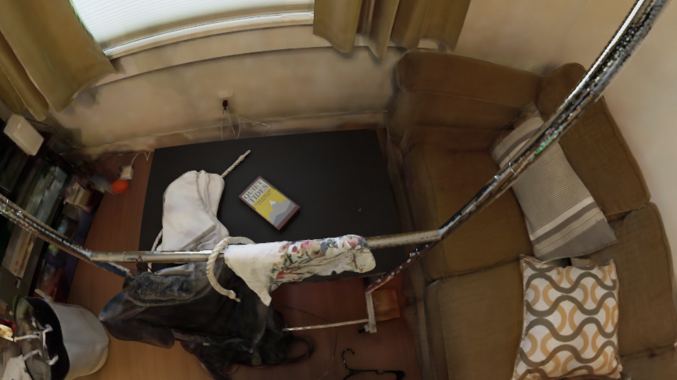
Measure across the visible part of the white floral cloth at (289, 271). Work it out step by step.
Physical size ~ 24.6 cm
Endpoints: (239, 276), (375, 264)
Apparent size = sqrt((375 - 239)**2 + (276 - 264)**2) = 137 px
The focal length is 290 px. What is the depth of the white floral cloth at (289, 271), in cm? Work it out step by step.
Depth = focal length * physical size / apparent size = 290 * 24.6 / 137 = 52.1 cm
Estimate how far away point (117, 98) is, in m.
1.15
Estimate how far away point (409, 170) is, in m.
1.11
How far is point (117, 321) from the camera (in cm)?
47.7
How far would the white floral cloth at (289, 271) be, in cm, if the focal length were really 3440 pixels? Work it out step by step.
Depth = focal length * physical size / apparent size = 3440 * 24.6 / 137 = 617.7 cm
